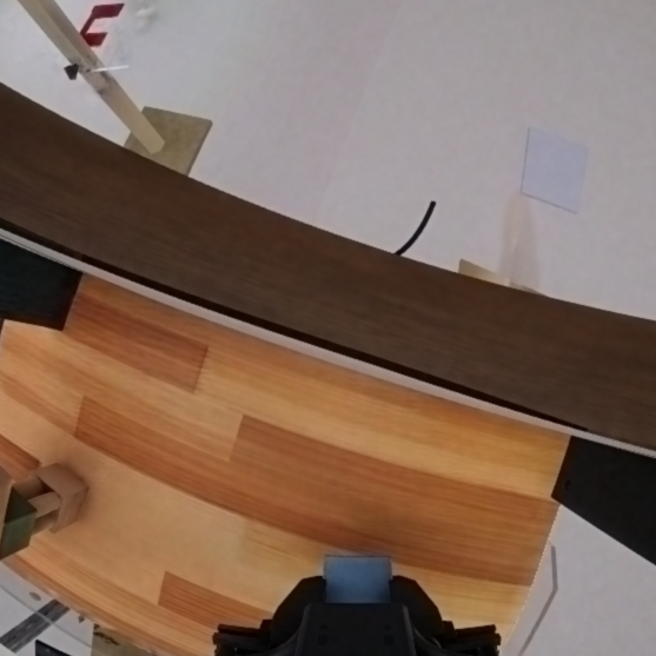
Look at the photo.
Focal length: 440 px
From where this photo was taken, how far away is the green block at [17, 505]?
Maybe 7.2 inches.

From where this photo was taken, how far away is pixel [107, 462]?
Maybe 9.8 inches.

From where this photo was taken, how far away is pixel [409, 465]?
Maybe 9.3 inches.

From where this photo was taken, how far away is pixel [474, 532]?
Maybe 9.1 inches.

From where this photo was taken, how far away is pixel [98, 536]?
Maybe 9.6 inches.

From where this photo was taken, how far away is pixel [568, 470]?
Maybe 8.7 inches.

